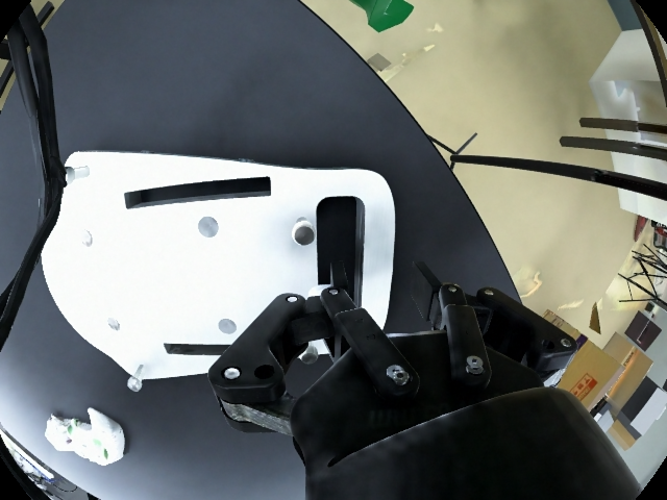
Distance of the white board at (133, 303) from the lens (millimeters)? 153 millimeters from the camera.
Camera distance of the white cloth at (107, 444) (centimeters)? It's 20.1 centimeters away.
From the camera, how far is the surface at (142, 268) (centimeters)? Roughly 14.6 centimeters.
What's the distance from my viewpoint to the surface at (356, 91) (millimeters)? The camera is 149 millimeters from the surface at (356, 91).
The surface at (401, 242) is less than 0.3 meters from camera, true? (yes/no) Yes
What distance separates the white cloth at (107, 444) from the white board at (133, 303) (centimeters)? I get 27.8 centimeters.
